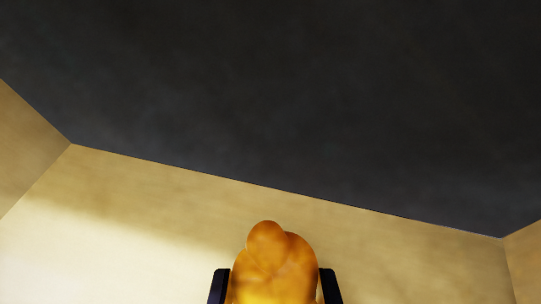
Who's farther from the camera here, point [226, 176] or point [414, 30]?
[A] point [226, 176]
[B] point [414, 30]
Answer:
A
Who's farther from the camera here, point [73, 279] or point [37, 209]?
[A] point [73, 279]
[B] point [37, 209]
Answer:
B
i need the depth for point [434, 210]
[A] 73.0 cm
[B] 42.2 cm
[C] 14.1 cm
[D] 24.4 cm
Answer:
C
